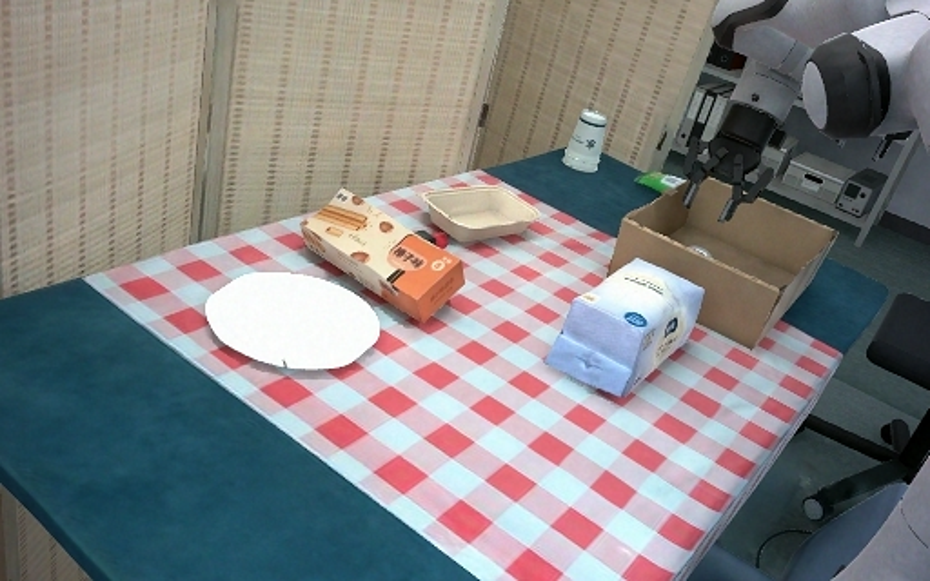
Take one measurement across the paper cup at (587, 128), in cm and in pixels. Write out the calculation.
Physical size ≈ 10.5 cm
Opposite edges: (581, 161), (591, 111)
Size in pixels = √((591 − 581)² + (161 − 111)²) = 51 px
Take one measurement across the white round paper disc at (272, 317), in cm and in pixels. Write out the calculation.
Physical size ≈ 20.3 cm
Opposite edges: (205, 308), (379, 333)
Size in pixels = √((379 − 205)² + (333 − 308)²) = 176 px
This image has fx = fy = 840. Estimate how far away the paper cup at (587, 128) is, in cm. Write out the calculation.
Depth = focal length × physical size ÷ size in pixels = 840 × 10.5 ÷ 51 = 172.9 cm
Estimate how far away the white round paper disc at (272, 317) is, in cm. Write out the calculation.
Depth = focal length × physical size ÷ size in pixels = 840 × 20.3 ÷ 176 = 96.9 cm
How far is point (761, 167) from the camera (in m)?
1.265
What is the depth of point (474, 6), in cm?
143.8
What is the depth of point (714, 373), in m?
1.132
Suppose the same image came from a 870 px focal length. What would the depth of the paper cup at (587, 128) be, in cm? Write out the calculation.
Depth = focal length × physical size ÷ size in pixels = 870 × 10.5 ÷ 51 = 179.1 cm
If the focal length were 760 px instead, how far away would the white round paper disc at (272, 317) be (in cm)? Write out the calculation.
Depth = focal length × physical size ÷ size in pixels = 760 × 20.3 ÷ 176 = 87.7 cm
